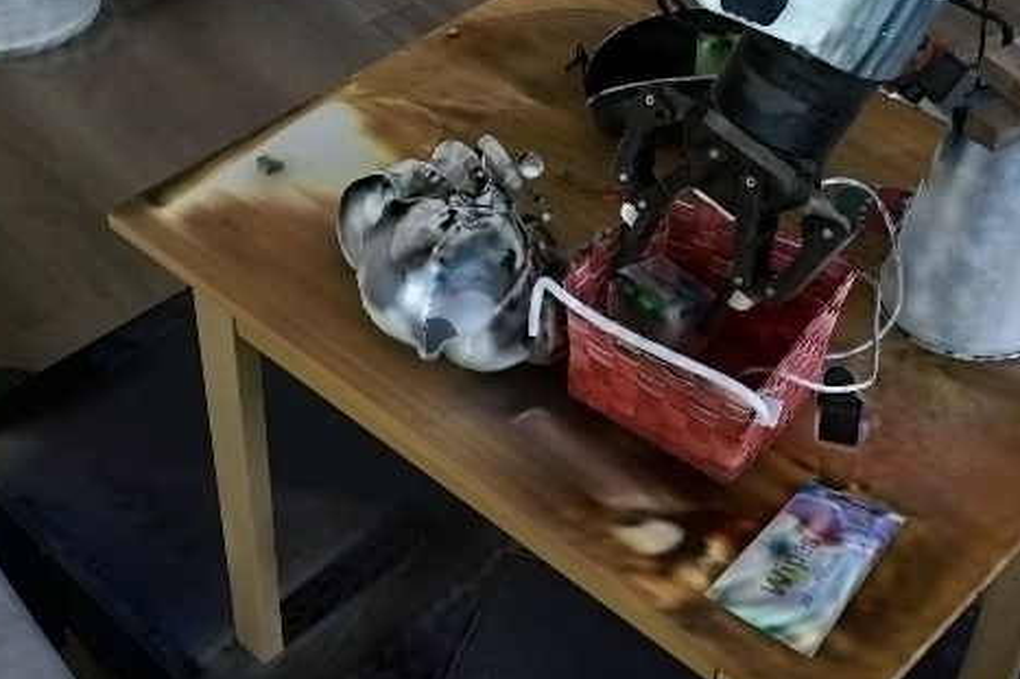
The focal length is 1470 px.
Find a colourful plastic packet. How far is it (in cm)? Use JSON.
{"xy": [831, 525], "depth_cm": 81.6}
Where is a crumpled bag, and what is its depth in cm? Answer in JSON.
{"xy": [437, 230], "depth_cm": 88.4}
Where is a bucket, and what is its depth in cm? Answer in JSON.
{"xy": [1003, 249], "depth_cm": 86.2}
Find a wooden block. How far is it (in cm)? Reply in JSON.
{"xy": [988, 123], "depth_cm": 82.4}
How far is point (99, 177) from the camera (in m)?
2.585
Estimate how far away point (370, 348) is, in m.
0.929
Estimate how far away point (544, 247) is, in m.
0.906
